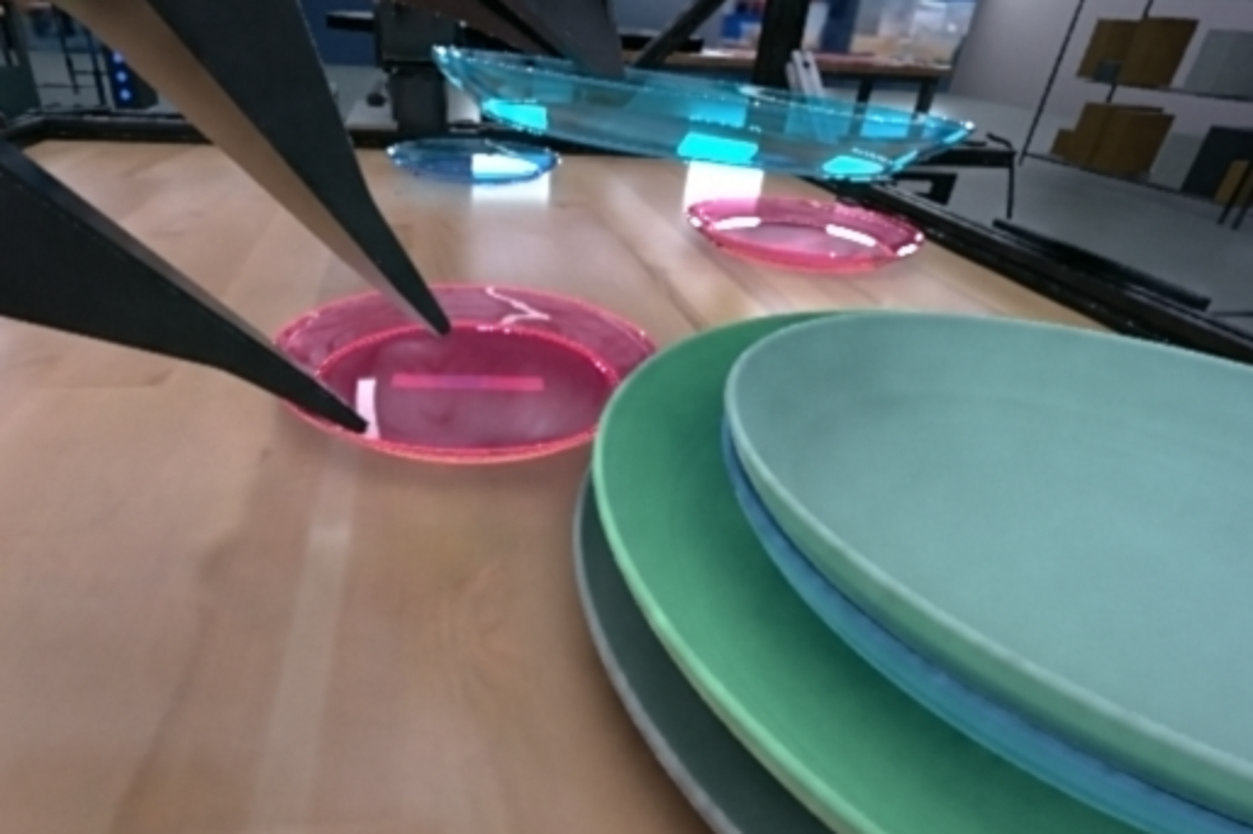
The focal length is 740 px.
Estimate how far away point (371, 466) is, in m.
0.25
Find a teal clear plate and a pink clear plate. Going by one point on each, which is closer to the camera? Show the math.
Teal clear plate: at (683, 115), depth ~ 15.9 cm
Pink clear plate: at (847, 240), depth ~ 52.3 cm
Comparison: 15.9 < 52.3
Closer: teal clear plate
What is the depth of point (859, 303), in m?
0.41
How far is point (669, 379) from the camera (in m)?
0.23
